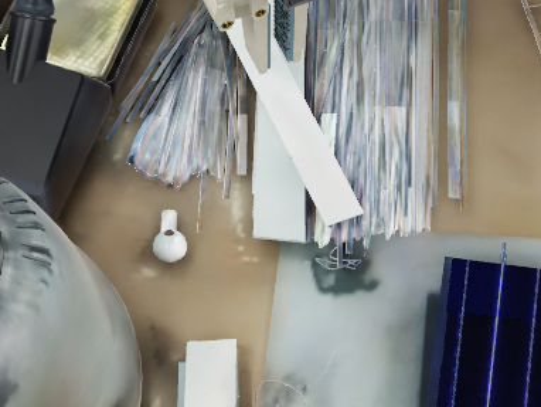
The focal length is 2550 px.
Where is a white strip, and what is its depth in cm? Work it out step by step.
Pixel: (278, 98)
Opposite edges: (276, 128), (310, 110)
Apparent span = √((310 − 276)² + (128 − 110)²) = 38 px
True span ≈ 2.1 cm
Depth = focal length × true span / apparent span = 2550 × 2.1 / 38 = 140.9 cm
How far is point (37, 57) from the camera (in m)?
1.318
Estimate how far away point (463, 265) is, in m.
1.287
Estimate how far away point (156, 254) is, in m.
1.311
